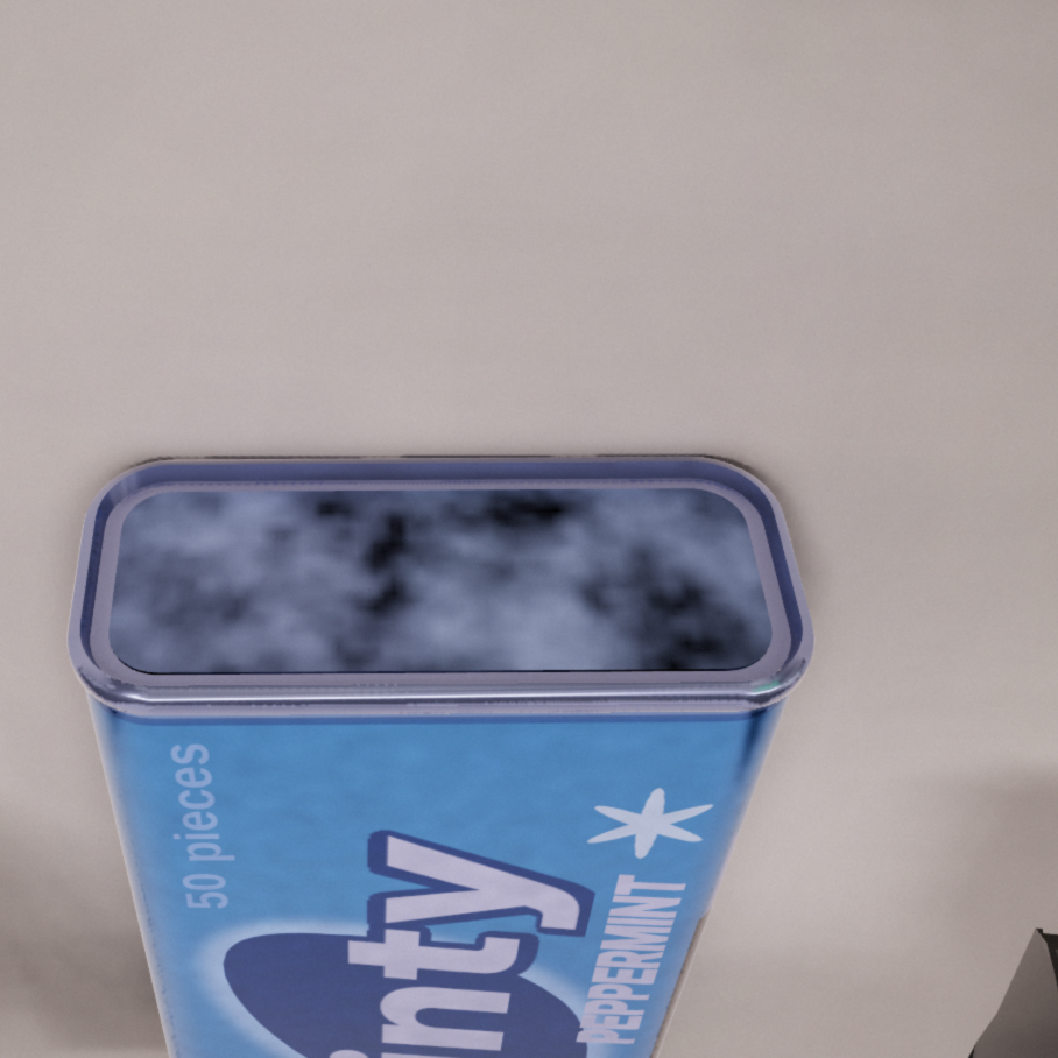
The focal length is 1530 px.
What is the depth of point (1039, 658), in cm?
10.5
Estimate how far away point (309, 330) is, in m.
0.082
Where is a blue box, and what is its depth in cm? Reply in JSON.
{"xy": [274, 724], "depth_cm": 8.0}
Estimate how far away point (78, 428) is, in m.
0.088
